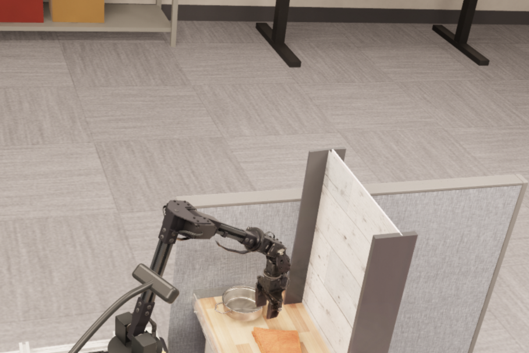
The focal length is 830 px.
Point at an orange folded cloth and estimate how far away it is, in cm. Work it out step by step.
Pixel: (283, 343)
Edges: (257, 344), (300, 348)
Span in the image = √((300 - 257)² + (348 - 344)²) = 43 px
Actual span ≈ 9.5 cm
Distance = focal length · actual span / span in the image = 830 · 9.5 / 43 = 183.4 cm
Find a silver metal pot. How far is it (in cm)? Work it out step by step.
Pixel: (237, 309)
Edges: (222, 294), (261, 311)
Span in the image = √((261 - 222)² + (311 - 294)²) = 43 px
Actual span ≈ 10.0 cm
Distance = focal length · actual span / span in the image = 830 · 10.0 / 43 = 193.0 cm
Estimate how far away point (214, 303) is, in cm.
194.0
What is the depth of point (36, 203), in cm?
329.6
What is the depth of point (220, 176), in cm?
367.6
